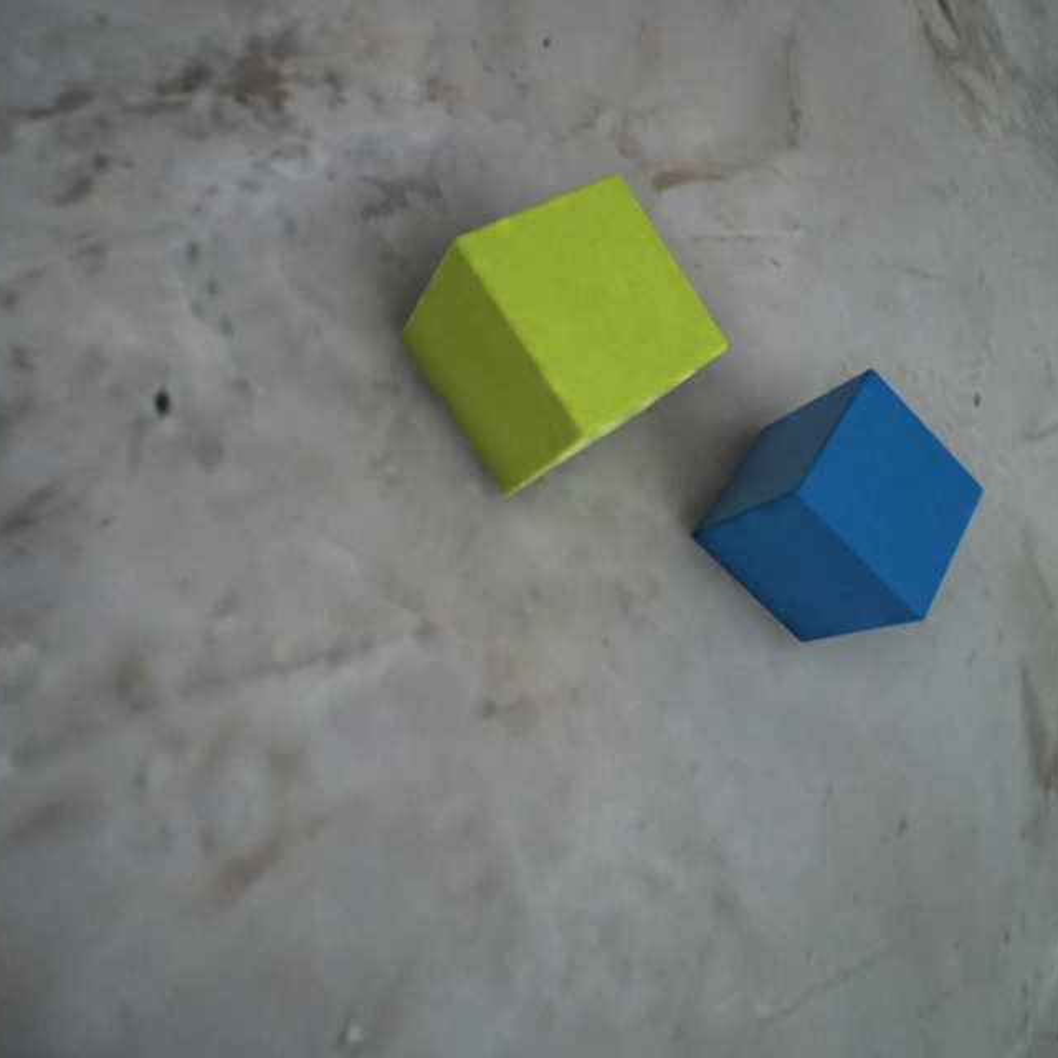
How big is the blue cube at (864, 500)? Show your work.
Real size ≈ 4.0 cm
Edge pixels: (764, 606), (930, 432)
Size in the image = √((930 − 764)² + (606 − 432)²) = 240 px
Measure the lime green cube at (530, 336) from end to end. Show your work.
Real size ≈ 4.0 cm
Edge pixels: (438, 395), (666, 249)
Size in the image = √((666 − 438)² + (395 − 249)²) = 271 px
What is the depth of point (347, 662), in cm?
11.5
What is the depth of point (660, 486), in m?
0.146
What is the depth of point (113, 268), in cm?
11.2
